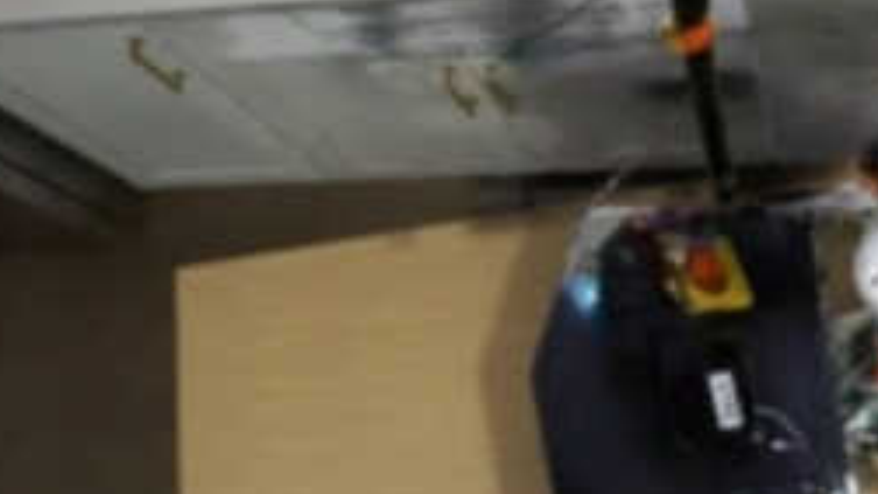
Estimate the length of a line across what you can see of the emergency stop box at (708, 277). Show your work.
Real size ≈ 10.3 cm
Edge pixels: (690, 235), (724, 315)
Size in pixels = √((724 − 690)² + (315 − 235)²) = 87 px
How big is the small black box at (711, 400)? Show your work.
Real size ≈ 13.4 cm
Edge pixels: (701, 336), (719, 451)
Size in pixels = √((719 − 701)² + (451 − 336)²) = 116 px
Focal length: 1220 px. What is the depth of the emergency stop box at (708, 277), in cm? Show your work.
Distance = focal length × real size / size in pixels = 1220 × 10.3 / 87 = 144.4 cm
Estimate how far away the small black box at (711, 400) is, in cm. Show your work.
Distance = focal length × real size / size in pixels = 1220 × 13.4 / 116 = 140.9 cm
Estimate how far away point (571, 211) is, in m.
1.77
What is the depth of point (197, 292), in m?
1.84
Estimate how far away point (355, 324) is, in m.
1.78
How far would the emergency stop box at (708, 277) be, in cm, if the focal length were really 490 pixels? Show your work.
Distance = focal length × real size / size in pixels = 490 × 10.3 / 87 = 58.0 cm
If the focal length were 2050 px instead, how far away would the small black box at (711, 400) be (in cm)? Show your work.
Distance = focal length × real size / size in pixels = 2050 × 13.4 / 116 = 236.8 cm
